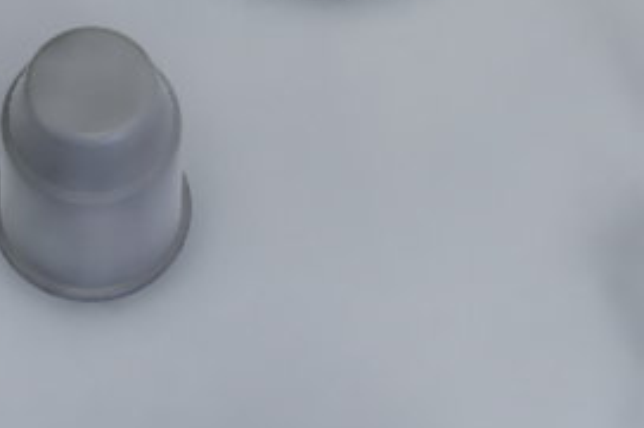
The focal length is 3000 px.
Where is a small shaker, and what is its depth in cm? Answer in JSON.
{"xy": [102, 183], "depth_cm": 63.9}
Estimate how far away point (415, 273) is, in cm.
68.9
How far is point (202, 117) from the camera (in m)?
0.708
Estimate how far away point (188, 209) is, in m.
0.692
